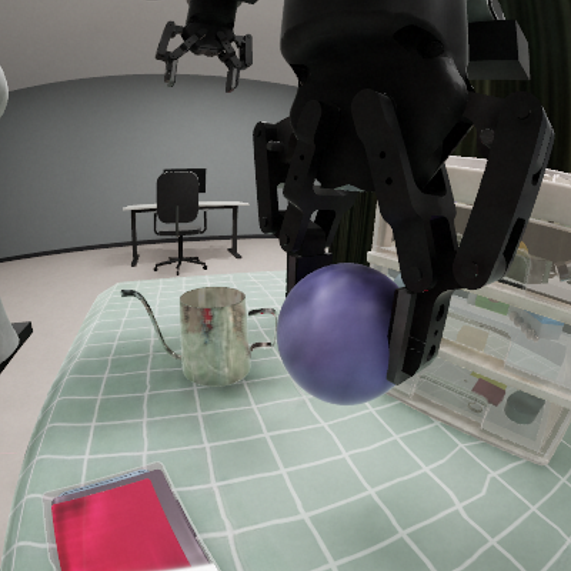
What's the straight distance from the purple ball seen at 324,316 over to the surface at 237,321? 7 inches
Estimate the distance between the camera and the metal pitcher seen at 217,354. 11 inches
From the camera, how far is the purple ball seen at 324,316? 4 inches
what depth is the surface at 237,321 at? 11 inches
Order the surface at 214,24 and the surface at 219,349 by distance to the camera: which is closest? The surface at 219,349
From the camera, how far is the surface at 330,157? 5 inches
